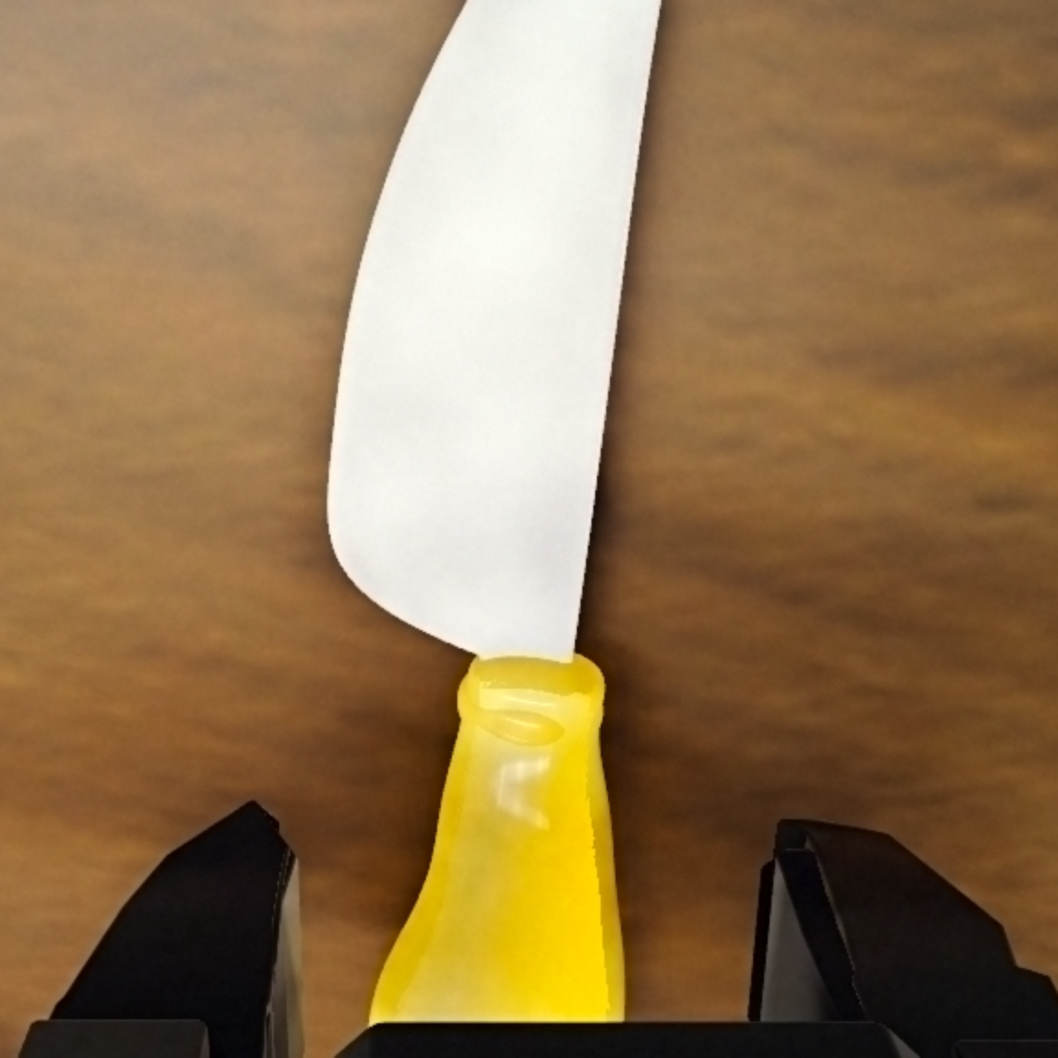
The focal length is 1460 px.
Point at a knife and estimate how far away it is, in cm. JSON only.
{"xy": [535, 94], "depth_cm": 12.7}
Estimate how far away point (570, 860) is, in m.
0.140
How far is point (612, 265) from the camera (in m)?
0.130
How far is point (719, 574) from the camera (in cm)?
14.7
